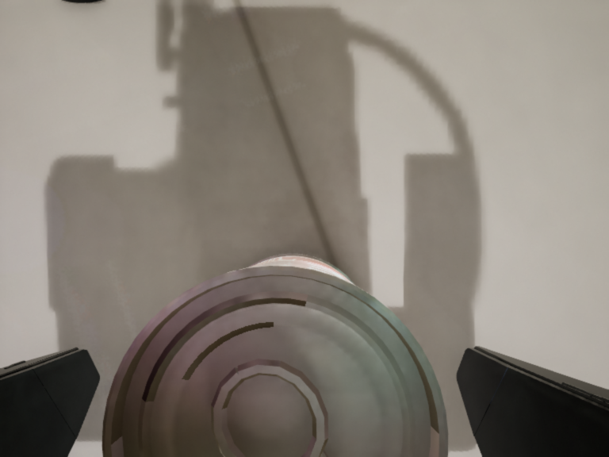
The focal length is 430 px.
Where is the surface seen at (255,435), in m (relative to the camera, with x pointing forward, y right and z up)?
(0.070, -0.008, -0.034)

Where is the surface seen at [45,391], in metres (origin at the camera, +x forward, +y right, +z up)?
(0.082, -0.050, -0.031)

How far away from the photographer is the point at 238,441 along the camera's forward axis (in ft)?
0.23

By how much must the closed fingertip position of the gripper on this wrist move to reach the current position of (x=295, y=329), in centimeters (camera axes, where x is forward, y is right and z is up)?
(-2.6, 0.5, 0.9)

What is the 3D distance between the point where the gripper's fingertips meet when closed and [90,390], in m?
0.04

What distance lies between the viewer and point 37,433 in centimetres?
8.0

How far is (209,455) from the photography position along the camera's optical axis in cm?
7.0

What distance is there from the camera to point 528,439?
0.07 m

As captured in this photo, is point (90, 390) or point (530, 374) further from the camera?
point (90, 390)

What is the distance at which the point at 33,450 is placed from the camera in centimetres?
7.9

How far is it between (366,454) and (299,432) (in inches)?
0.45

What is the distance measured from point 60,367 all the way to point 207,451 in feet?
0.13

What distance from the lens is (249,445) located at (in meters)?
0.07

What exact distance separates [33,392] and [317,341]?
5.4 cm

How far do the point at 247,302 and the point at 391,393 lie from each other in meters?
0.03

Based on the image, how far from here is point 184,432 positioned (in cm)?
7.0

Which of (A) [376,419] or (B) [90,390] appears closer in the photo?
(A) [376,419]

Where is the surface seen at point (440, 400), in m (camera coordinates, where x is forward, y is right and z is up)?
(0.066, 0.021, -0.026)

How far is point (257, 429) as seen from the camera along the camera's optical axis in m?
0.07

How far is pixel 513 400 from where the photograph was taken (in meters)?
0.08

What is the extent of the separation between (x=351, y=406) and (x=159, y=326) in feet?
0.11

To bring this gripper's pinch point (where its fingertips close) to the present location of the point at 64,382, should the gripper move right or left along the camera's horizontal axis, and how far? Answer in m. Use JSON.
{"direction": "left", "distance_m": 0.043}

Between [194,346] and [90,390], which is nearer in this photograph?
[194,346]
